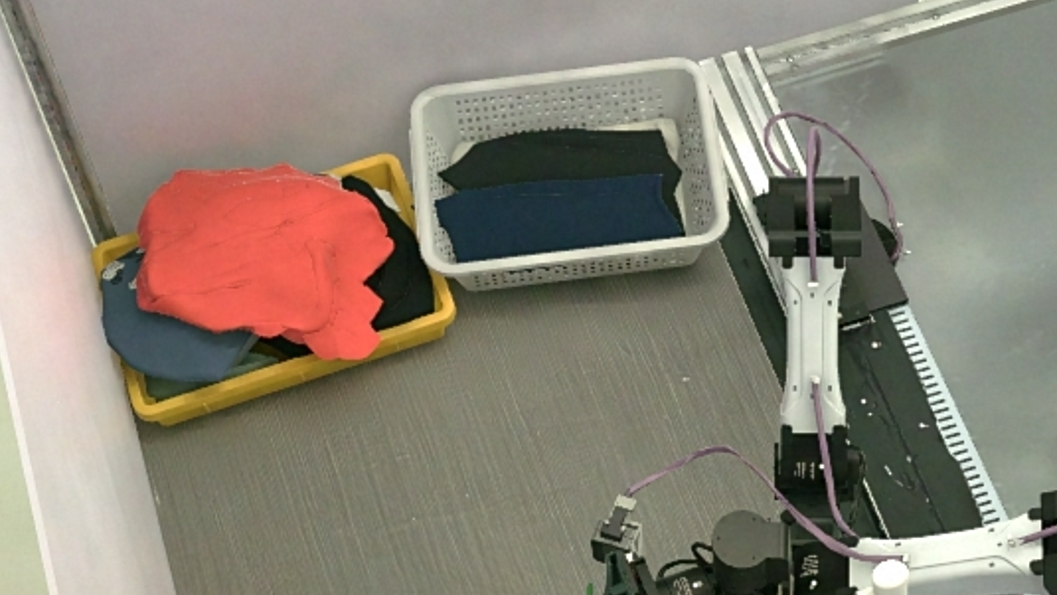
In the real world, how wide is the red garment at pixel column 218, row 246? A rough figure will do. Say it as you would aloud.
twenty-seven centimetres
